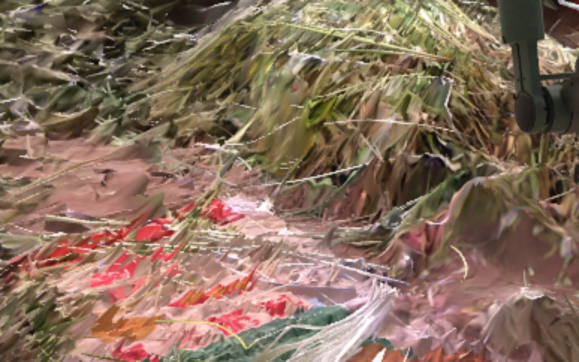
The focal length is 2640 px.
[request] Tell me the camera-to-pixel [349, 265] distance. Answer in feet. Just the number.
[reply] 13.7
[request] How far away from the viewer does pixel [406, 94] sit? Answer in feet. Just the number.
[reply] 14.2
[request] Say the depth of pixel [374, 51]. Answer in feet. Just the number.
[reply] 14.6
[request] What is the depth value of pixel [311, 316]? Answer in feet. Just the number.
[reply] 13.2
